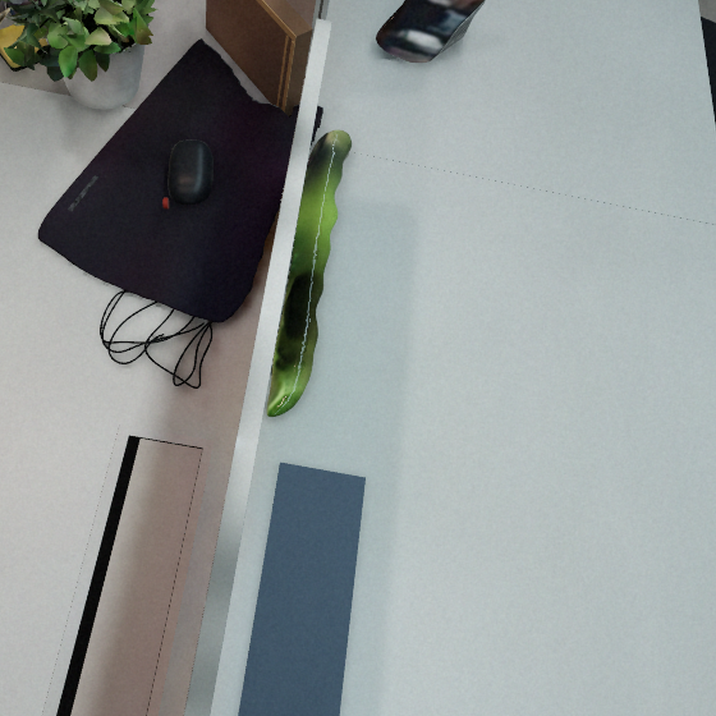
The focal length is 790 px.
how far away is the plant @ (95, 68) from pixel (106, 105)
A rough figure will do. Don't use digits. Eighteen centimetres
Report the depth value at pixel (587, 477). A rough figure will do. Don't use digits. One hundred seven centimetres
i need the depth for the plant @ (95, 68)
A rough figure will do. Don't use digits. Ninety-eight centimetres
Tell me how far into the scene the mouse mat @ (95, 232) sits, measured from the camera. A rough figure will do. Don't use digits. One hundred seven centimetres
